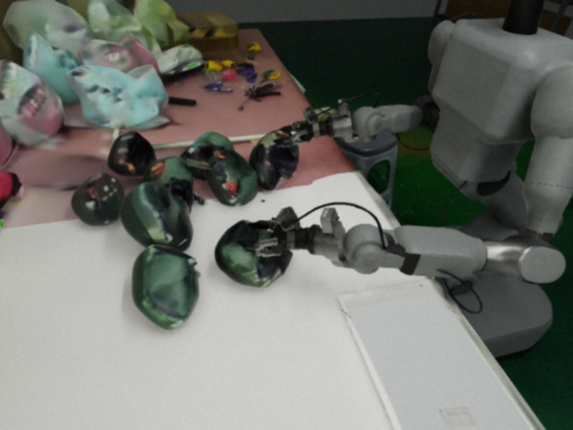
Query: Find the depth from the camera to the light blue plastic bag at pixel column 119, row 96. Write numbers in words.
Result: five feet
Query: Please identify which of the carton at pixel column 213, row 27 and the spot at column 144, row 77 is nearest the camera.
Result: the spot at column 144, row 77
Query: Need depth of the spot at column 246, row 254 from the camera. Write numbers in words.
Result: three feet
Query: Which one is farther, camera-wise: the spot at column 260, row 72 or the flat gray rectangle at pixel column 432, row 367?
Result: the spot at column 260, row 72
